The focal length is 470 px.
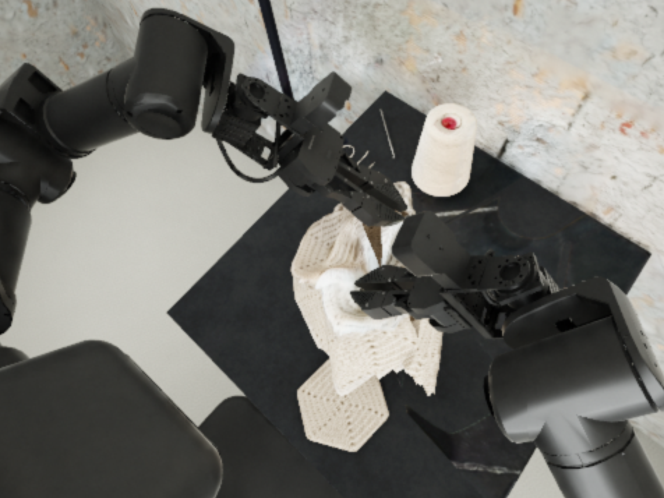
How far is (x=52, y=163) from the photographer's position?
0.651m

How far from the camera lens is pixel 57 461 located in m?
0.245

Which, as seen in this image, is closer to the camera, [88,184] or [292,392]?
[292,392]

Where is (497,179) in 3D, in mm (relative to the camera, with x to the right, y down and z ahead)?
(369, -153, 1036)

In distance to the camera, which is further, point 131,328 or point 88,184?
point 88,184

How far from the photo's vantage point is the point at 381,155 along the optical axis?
1085 mm

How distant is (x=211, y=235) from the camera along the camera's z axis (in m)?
1.883

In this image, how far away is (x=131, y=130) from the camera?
0.585m

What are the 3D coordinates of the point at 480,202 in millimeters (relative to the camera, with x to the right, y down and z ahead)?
(324, -98, 1009)

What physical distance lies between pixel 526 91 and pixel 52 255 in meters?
1.798

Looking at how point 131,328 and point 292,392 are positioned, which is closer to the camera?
point 292,392

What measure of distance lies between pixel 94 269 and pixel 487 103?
1556 mm

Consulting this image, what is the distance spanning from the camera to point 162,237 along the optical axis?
1.891m

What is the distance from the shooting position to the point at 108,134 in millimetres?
594

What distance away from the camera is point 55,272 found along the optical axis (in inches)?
72.71

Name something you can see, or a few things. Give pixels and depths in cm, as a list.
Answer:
- cream cord spool (447, 140): 87.7 cm
- black pipe (282, 74): 115.4 cm

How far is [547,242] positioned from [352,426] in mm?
548

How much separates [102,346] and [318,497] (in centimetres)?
99.6
